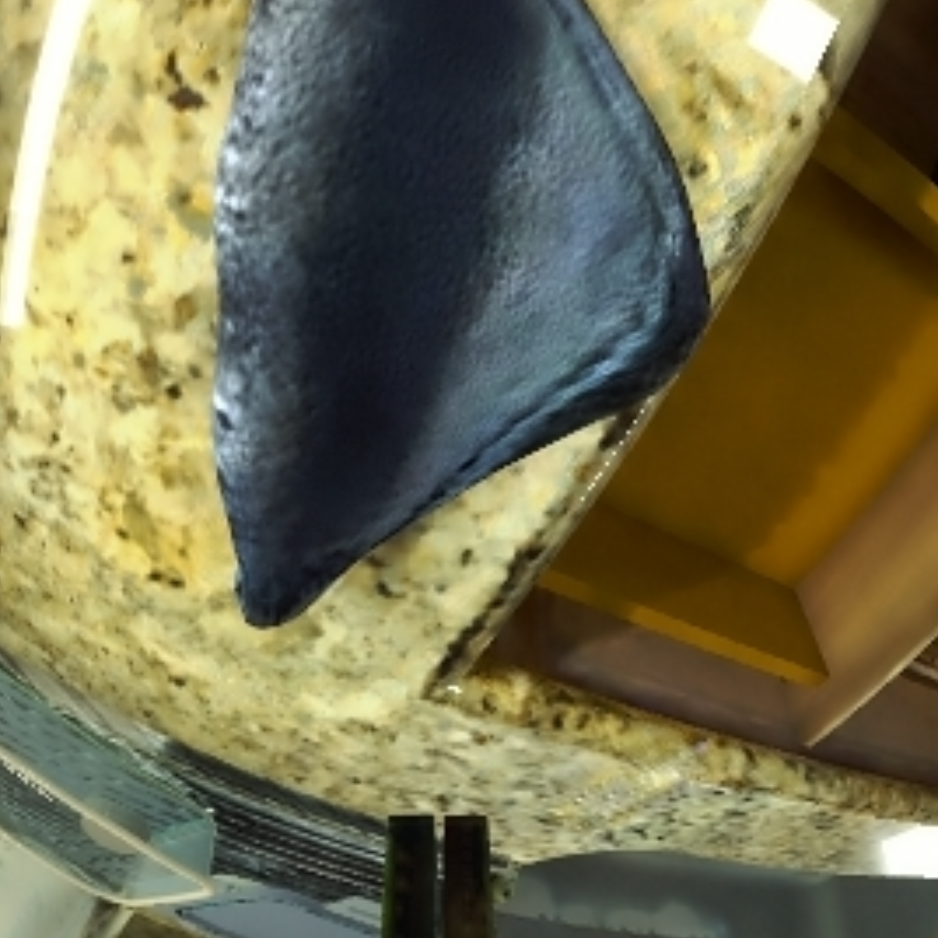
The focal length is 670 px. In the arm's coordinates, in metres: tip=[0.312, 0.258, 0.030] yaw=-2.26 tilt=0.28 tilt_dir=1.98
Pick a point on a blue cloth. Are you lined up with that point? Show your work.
Blue cloth: pixel (362, 236)
Where the gripper would land: (487, 453)
Offset right in the picture ≈ -0.031 m
Offset up in the picture ≈ 0.073 m
Picture right, in the arm's axes = (cos(yaw), sin(yaw)) = (cos(-2.26), sin(-2.26)) = (-0.636, -0.772)
Picture up, in the arm's axes = (-sin(yaw), cos(yaw)) = (0.772, -0.636)
Move = offset right × picture right + offset up × picture up = -0.031 × (-0.636, -0.772) + 0.073 × (0.772, -0.636) = (0.076, -0.022) m
Goal = tip + move = (0.312, 0.258) + (0.076, -0.022) = (0.388, 0.236) m
Length of the move = √(0.076² + (-0.022)²) = 0.079 m
Lined up (within 0.02 m)? 0.079 ≥ 0.02, so no
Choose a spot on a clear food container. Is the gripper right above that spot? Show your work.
Clear food container: pixel (12, 792)
Where the gripper would land: (487, 453)
Offset right in the picture ≈ -0.307 m
Offset up in the picture ≈ -0.288 m
Picture right, in the arm's axes = (cos(yaw), sin(yaw)) = (cos(-2.26), sin(-2.26)) = (-0.636, -0.772)
Picture up, in the arm's axes = (-sin(yaw), cos(yaw)) = (0.772, -0.636)
Move = offset right × picture right + offset up × picture up = -0.307 × (-0.636, -0.772) + (-0.288) × (0.772, -0.636) = (-0.027, 0.420) m
Goal = tip + move = (0.312, 0.258) + (-0.027, 0.420) = (0.285, 0.678) m
Length of the move = √((-0.027)² + 0.420²) = 0.421 m
Lined up (within 0.02 m)? 0.421 ≥ 0.02, so no
